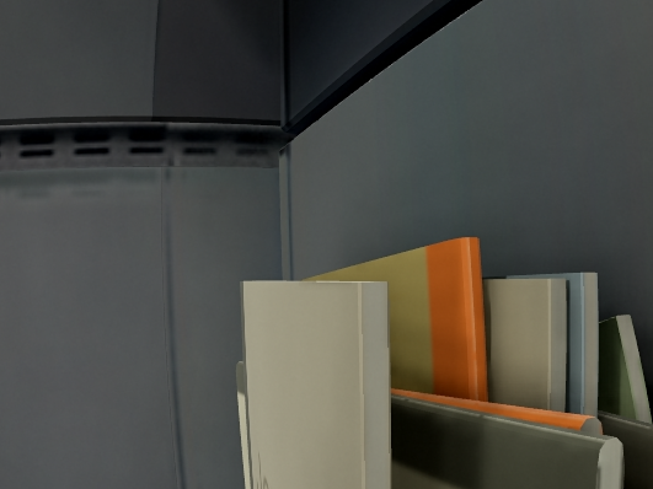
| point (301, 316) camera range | 8.2 centimeters |
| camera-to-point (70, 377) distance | 23.4 centimeters |
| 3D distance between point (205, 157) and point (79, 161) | 5.8 centimeters |
